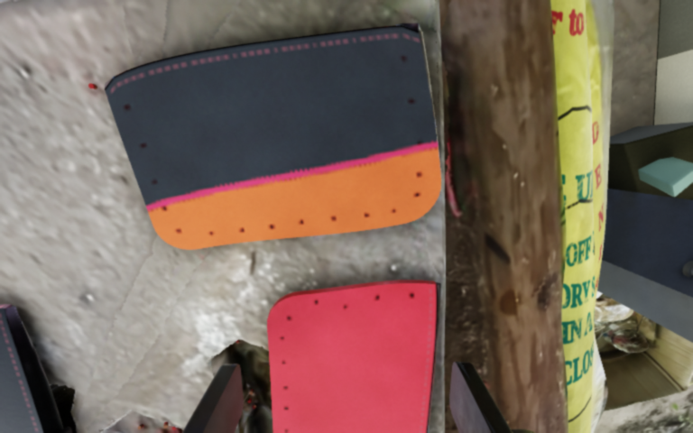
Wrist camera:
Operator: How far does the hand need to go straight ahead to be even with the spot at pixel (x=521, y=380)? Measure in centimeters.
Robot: 3.9 centimeters
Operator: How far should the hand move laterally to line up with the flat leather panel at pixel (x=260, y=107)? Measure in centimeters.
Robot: Left: 3.1 centimeters
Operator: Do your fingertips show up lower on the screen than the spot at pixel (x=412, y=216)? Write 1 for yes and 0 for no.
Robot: 1
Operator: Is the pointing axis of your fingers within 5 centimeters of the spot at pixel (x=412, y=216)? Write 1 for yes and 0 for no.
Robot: 0
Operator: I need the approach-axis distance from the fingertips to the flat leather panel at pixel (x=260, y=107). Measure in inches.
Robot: 0.2 inches
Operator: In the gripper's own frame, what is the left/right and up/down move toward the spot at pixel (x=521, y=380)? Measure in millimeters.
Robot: Right: 100 millimeters, then down: 42 millimeters
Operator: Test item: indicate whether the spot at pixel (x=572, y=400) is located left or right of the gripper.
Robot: Right
